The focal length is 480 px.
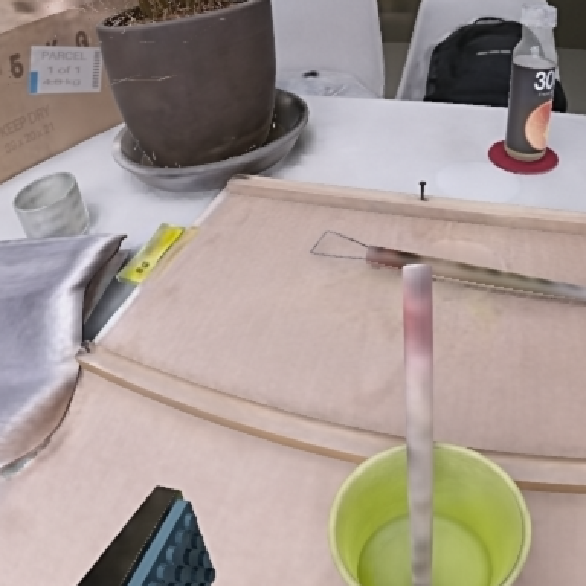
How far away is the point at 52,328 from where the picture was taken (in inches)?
15.51

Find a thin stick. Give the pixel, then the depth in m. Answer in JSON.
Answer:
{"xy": [415, 362], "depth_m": 0.177}

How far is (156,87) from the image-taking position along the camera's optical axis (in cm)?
48.6

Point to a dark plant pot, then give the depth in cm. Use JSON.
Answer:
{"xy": [214, 66], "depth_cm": 47.9}

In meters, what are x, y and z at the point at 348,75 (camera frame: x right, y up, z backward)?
(0.162, 0.684, -1.411)

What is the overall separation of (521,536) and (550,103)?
482mm

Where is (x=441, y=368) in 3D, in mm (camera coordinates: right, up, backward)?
(104, -57, -335)

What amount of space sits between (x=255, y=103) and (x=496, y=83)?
28.65 inches

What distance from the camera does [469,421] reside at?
299mm

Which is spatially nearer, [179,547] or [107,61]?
[179,547]

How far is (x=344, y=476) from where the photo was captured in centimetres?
28.9

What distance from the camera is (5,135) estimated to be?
24.98 inches

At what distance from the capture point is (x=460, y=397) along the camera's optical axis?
314 millimetres

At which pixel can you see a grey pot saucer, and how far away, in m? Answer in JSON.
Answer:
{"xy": [292, 122], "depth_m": 0.621}

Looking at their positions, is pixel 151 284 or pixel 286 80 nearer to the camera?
pixel 151 284

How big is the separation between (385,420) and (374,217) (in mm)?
232

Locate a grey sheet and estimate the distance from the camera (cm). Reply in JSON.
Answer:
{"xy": [2, 333], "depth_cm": 40.5}

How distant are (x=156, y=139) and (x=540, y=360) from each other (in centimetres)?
47.1

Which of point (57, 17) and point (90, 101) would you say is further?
point (90, 101)

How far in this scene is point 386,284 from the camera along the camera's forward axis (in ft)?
1.332

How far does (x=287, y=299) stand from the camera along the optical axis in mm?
411
